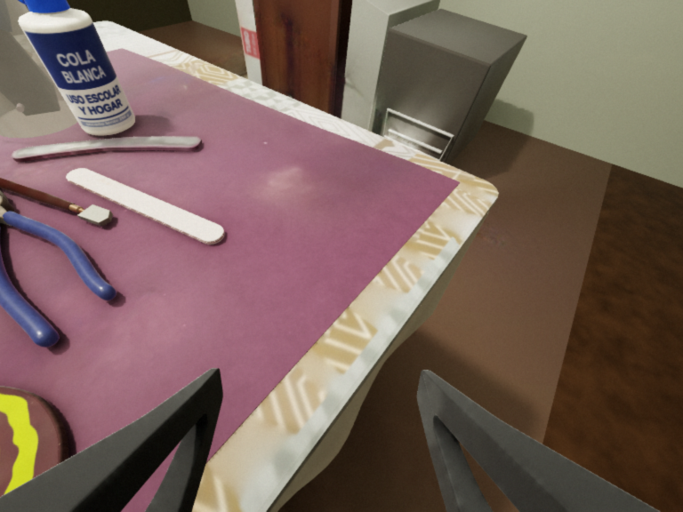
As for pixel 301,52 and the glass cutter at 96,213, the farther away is pixel 301,52.
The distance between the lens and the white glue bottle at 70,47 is 0.24 m.
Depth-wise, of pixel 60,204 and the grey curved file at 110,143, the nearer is pixel 60,204.
